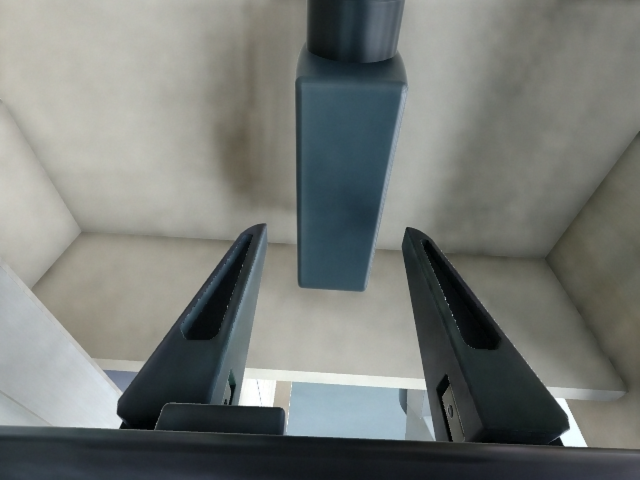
Q1. Is the dark pump bottle within 5 centimetres of the gripper's line of approach? Answer yes or no.
A1. yes

Q2. How much approach distance remains between the fingertips and the dark pump bottle?
A2. The dark pump bottle is 1.3 centimetres ahead.

Q3. In which direction and by how much should the end effector translate sideways to align with the spot at pixel (356, 303)?
A3. Maybe 1.4 centimetres to the right.

Q4. Robot, how far forward along the approach axis is the spot at pixel (123, 47) from your fingertips?
A4. Looks like 7.6 centimetres.

Q5. Give me the range from the camera to the spot at pixel (60, 267).
A5. Somewhere near 20.3 centimetres.

Q6. Would the gripper have to move left or right to meet the spot at pixel (123, 47)?
A6. Left for the spot at pixel (123, 47).

